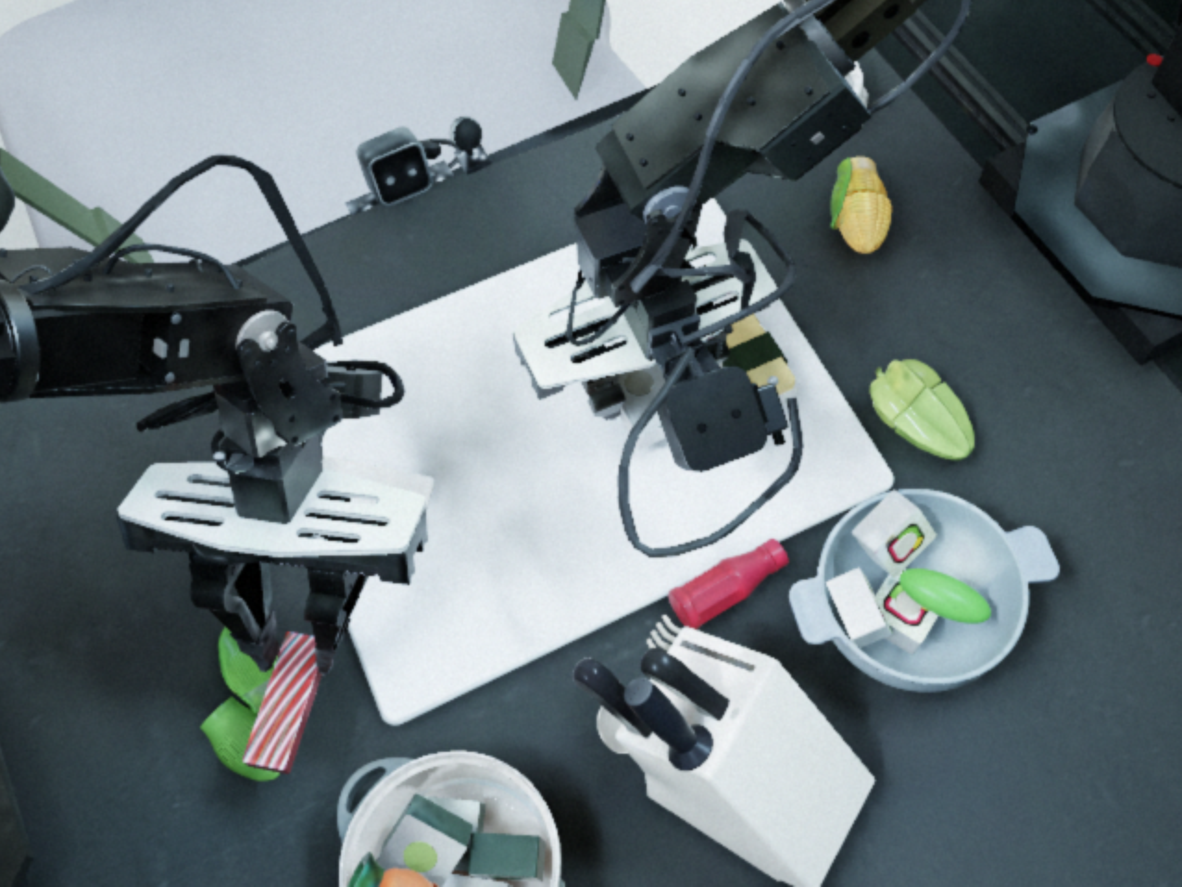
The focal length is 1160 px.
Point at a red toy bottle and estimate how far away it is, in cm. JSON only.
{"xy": [747, 571], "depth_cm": 71.3}
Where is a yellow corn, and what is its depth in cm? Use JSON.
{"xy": [866, 221], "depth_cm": 82.2}
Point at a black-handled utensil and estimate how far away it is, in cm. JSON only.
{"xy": [673, 728], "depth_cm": 53.8}
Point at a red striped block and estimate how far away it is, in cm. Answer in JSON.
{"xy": [278, 723], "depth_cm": 63.6}
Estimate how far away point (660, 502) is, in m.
0.757
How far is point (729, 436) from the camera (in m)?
0.600
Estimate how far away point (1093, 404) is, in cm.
78.8
